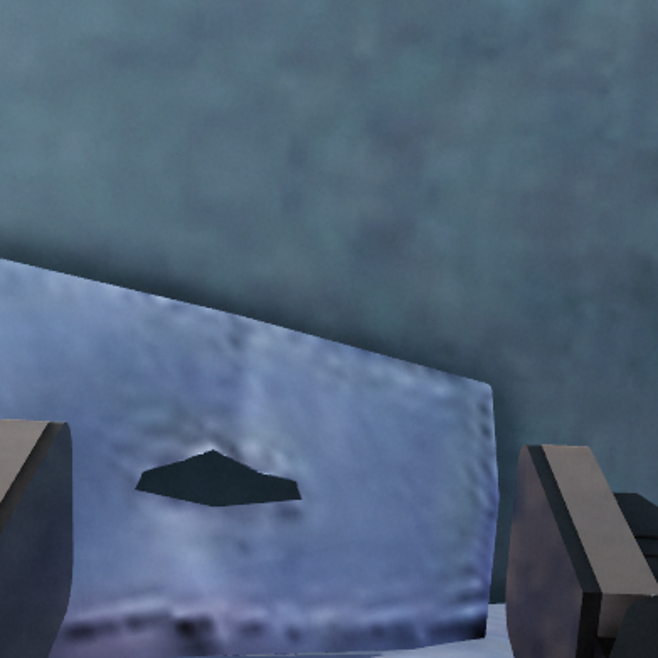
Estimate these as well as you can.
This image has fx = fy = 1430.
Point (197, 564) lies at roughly 18 cm from the camera.
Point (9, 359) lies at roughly 19 cm from the camera.
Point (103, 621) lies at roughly 17 cm from the camera.
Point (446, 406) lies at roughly 21 cm from the camera.
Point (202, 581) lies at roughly 18 cm from the camera.
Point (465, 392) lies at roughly 21 cm from the camera.
